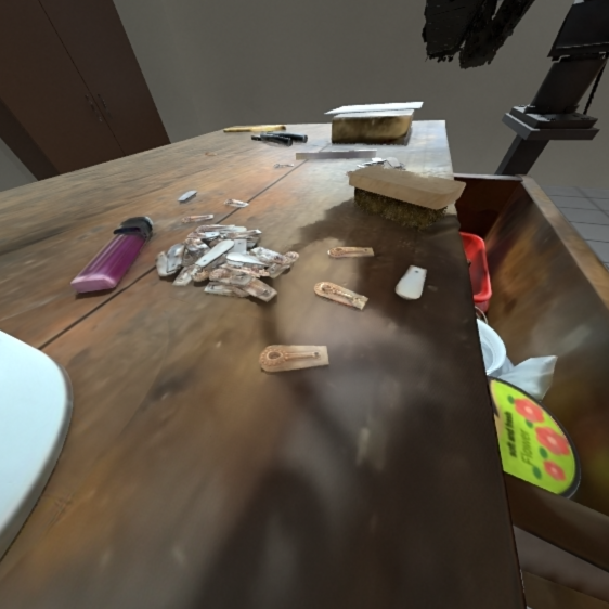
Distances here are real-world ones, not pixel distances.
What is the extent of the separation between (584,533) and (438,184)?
0.182m

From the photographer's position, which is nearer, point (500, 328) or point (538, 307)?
point (538, 307)

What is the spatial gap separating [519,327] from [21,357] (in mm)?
395

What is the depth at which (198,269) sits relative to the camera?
0.119 metres

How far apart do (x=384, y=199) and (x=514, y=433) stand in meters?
0.198

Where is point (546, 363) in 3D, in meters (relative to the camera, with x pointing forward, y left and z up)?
(0.185, -0.210, -0.055)

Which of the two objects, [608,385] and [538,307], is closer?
[608,385]

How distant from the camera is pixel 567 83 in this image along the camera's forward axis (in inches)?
14.59

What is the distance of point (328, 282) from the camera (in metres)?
0.113

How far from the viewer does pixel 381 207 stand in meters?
0.164

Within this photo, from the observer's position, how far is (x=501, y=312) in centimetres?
29.6

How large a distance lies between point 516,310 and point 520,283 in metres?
0.038

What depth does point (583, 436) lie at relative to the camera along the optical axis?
0.151 m

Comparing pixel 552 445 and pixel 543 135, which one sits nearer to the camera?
pixel 552 445

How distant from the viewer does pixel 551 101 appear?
387 mm

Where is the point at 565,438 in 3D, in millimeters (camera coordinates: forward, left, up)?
(149, -186, -99)

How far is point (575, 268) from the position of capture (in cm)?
20.9
